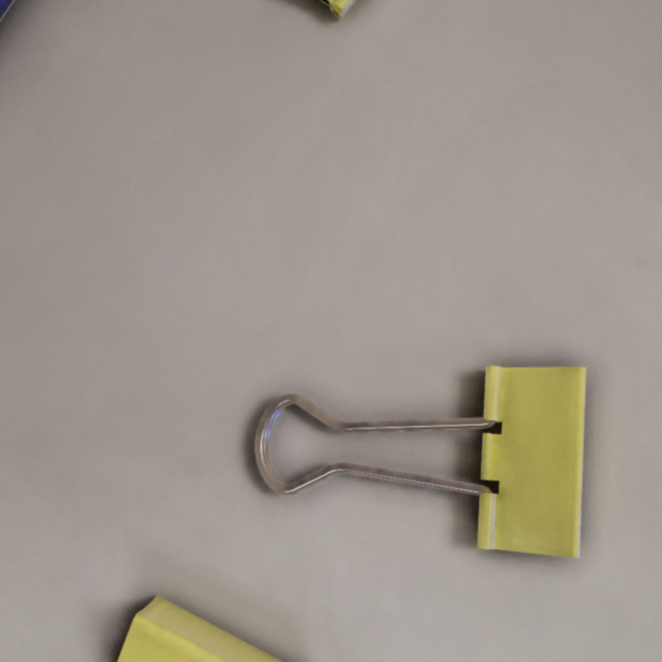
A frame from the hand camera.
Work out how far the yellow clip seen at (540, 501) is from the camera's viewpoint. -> 140 millimeters.
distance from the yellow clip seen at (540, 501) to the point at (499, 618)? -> 20 millimeters.
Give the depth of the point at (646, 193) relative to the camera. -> 154 millimeters.
